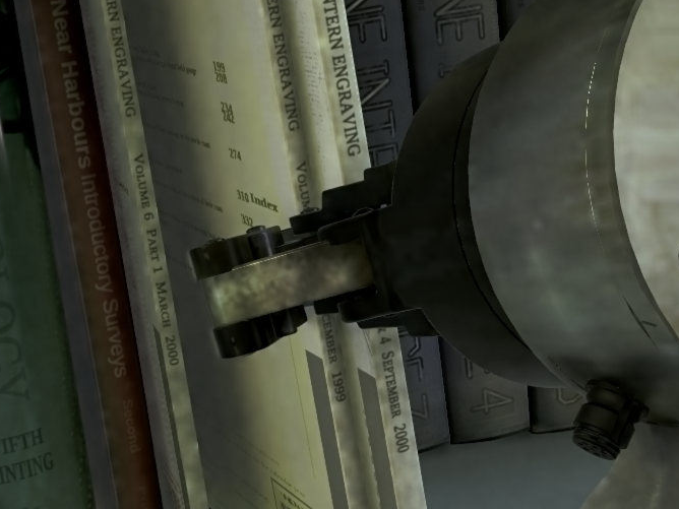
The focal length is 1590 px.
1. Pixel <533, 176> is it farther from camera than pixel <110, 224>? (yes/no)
no
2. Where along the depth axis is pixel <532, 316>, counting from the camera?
26.7 cm
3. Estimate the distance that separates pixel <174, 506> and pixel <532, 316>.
29.6 cm
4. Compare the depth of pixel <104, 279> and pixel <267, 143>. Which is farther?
pixel <104, 279>
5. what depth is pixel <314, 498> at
48.6 cm
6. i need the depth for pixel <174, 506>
53.9 cm
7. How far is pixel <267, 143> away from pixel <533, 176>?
19.7 cm
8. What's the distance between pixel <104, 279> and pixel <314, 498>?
9.9 cm
